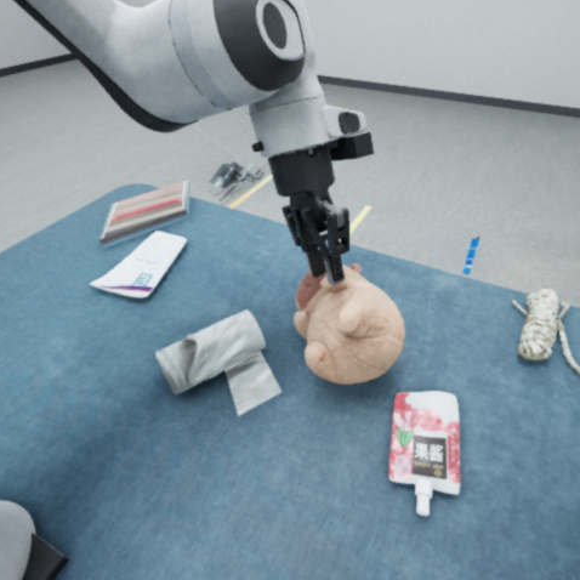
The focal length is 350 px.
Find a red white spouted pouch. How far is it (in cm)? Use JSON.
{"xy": [424, 422], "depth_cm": 46.1}
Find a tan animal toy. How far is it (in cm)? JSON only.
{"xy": [346, 329], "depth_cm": 41.7}
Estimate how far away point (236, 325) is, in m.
0.517
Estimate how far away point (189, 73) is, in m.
0.294
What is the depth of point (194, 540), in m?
0.384
